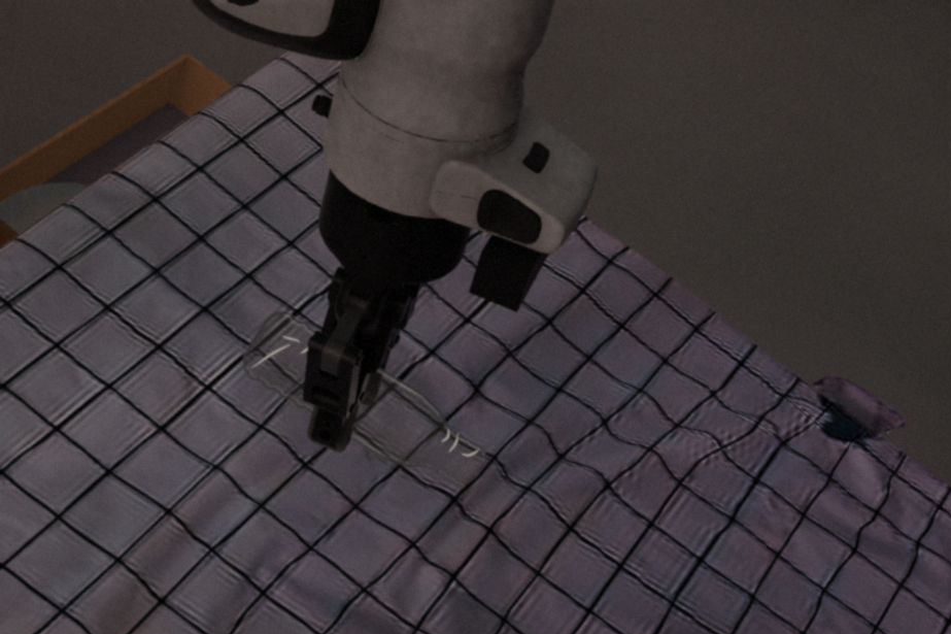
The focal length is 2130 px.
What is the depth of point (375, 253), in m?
1.030
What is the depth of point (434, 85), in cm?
96.2
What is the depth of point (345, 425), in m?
1.118
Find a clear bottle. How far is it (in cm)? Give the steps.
Pixel: (403, 439)
Opposite edges: (398, 463), (434, 404)
Apparent size = √((434 - 398)² + (463 - 404)²) = 69 px
Real size ≈ 3.7 cm
Distance from the camera = focal length × real size / apparent size = 2130 × 3.7 / 69 = 114.2 cm
